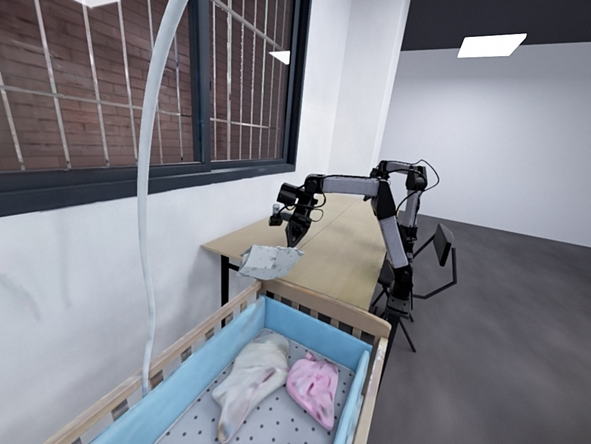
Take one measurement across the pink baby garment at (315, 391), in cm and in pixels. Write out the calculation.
Real size: about 17.0 cm
Endpoints: (302, 407), (337, 369)
Size in pixels = sqrt((337 - 302)^2 + (407 - 369)^2) = 52 px
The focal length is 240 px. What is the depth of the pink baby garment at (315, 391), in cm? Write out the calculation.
Distance = focal length * real size / size in pixels = 240 * 17.0 / 52 = 78.5 cm
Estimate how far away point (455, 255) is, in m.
1.33
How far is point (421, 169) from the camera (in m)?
1.28
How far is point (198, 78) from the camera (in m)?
1.02
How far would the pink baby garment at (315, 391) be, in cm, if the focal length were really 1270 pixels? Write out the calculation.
Distance = focal length * real size / size in pixels = 1270 * 17.0 / 52 = 415.2 cm
